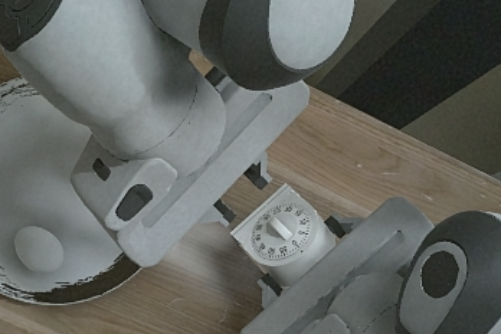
Exceeds 14 centimeters in width: the white egg at 46,252?

No

Looking at this photo, what's the depth of the white egg at 46,252? Give it in centimetres. Roughly is fine.

77 centimeters

